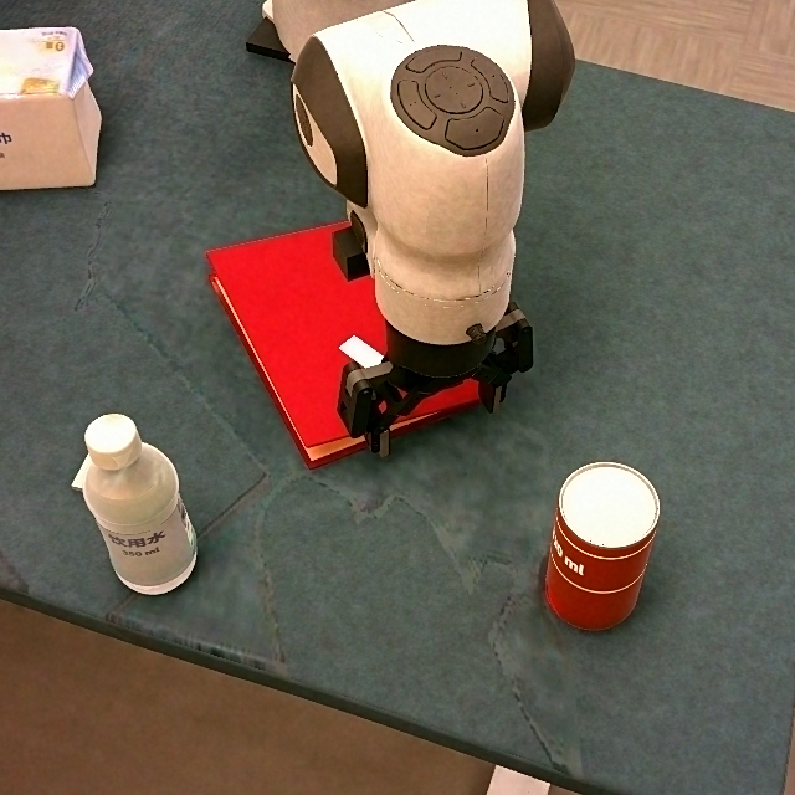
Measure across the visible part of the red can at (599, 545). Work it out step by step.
Real span ≈ 6.4 cm
Edge pixels: (552, 534), (648, 558)
Span in pixels = √((648 - 552)² + (558 - 534)²) = 99 px
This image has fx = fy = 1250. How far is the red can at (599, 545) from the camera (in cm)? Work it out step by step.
Depth = focal length × real span / span in pixels = 1250 × 6.4 / 99 = 80.8 cm
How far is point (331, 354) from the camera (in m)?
0.982
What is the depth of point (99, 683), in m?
1.612
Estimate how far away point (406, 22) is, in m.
0.752
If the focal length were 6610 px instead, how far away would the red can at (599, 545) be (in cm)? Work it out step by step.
Depth = focal length × real span / span in pixels = 6610 × 6.4 / 99 = 427.3 cm
